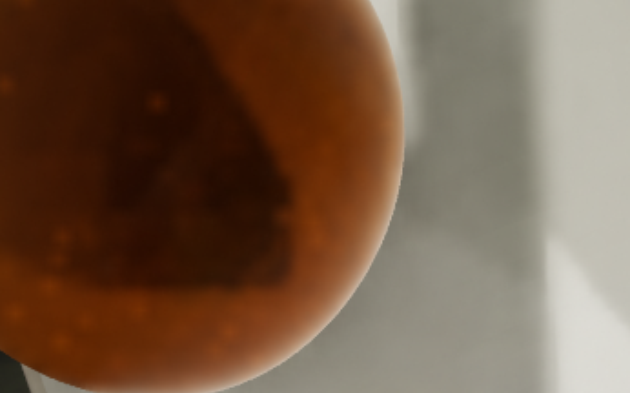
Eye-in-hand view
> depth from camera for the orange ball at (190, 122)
Roughly 143 millimeters.
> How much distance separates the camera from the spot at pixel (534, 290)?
221 millimeters, roughly.
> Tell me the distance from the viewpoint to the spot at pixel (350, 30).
Approximately 159 millimeters.
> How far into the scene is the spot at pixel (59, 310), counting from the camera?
Close to 148 millimeters.
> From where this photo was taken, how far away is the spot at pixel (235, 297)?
Around 151 millimeters.
